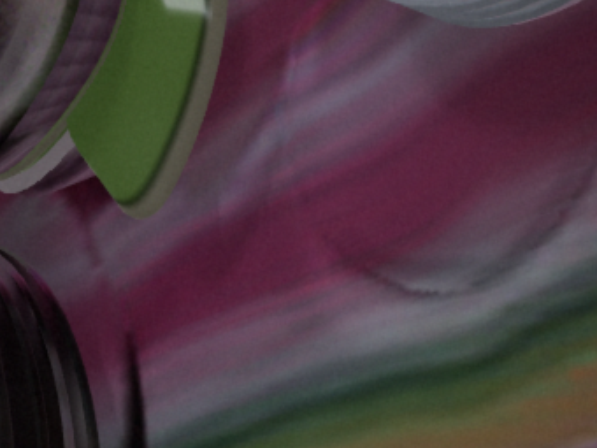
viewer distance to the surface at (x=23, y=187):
316 mm
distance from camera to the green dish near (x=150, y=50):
279 mm
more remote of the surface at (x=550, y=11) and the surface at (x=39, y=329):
the surface at (x=39, y=329)
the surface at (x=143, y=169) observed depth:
282 mm
